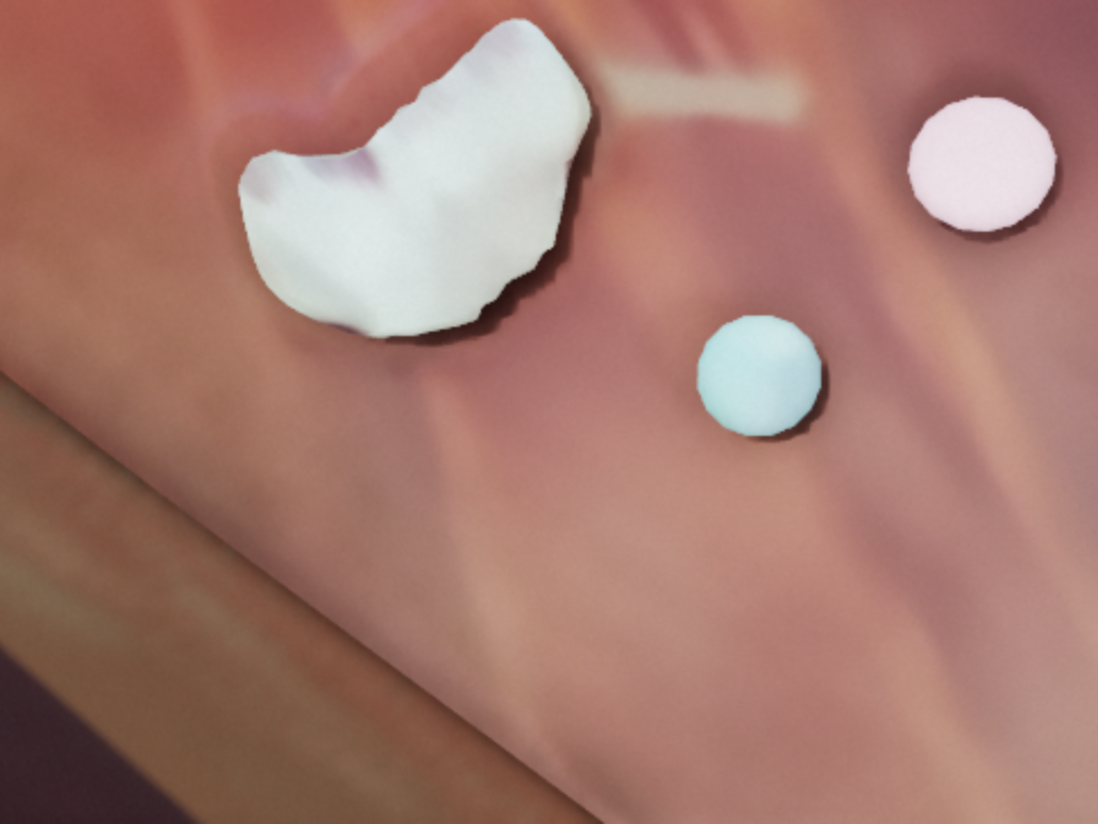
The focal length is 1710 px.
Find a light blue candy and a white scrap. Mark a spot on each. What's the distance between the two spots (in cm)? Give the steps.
Light blue candy: pixel (749, 391), depth ≈ 32.7 cm
White scrap: pixel (470, 209), depth ≈ 35.6 cm
Offset across the image ≈ 6.3 cm
Depth offset = 35.6 - 32.7 = 2.9 cm
Distance = √(offset across the image² + depth offset²) = √(6.3² + 2.9²) = 6.9 cm
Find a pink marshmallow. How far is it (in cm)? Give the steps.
Location: (963, 162)
Opposite edges: (932, 214), (1032, 114)
Size in pixels = √((1032 - 932)² + (214 - 114)²) = 141 px
Physical size ≈ 2.6 cm
Depth = focal length × physical size / size in pixels = 1710 × 2.6 / 141 = 31.5 cm
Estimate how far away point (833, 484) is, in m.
0.33
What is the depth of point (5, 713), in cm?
20.6
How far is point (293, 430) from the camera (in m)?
0.37
